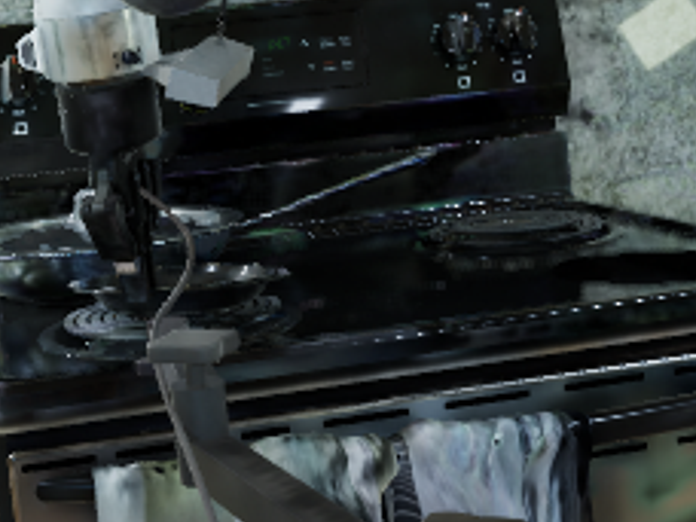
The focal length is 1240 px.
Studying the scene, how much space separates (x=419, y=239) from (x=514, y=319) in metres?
0.44

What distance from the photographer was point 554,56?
5.146 feet

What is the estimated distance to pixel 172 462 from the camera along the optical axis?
0.90 m

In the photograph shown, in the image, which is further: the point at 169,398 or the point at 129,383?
the point at 129,383

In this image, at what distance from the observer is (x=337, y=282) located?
122.0cm

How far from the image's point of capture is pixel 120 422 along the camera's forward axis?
3.107 ft

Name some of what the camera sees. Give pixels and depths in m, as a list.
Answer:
- burner (541, 218): 1.362 m

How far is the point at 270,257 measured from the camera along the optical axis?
4.557 ft

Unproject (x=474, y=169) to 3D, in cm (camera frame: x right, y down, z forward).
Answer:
(15.7, -11.5, 157.8)

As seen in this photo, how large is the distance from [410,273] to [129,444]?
0.42 metres

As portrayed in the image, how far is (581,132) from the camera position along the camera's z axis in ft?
5.61

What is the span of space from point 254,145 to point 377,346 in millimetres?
574

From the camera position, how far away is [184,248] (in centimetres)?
117.6

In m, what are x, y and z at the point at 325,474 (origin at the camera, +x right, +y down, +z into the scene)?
(-0.017, 0.150, 0.882)

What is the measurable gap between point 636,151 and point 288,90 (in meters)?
0.54

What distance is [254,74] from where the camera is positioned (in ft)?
4.80
